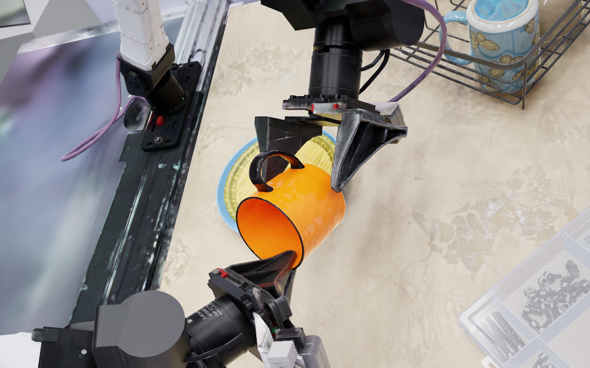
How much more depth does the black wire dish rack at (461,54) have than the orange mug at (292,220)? 17.3 centimetres.
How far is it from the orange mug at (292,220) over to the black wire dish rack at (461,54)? 33.6 centimetres.
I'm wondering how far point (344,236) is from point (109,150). 49.6 centimetres.
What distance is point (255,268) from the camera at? 62.8 centimetres.
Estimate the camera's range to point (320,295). 76.3 centimetres.
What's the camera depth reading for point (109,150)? 107.1 centimetres.
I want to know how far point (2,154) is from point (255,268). 77.6 centimetres.
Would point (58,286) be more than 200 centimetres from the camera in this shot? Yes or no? No.
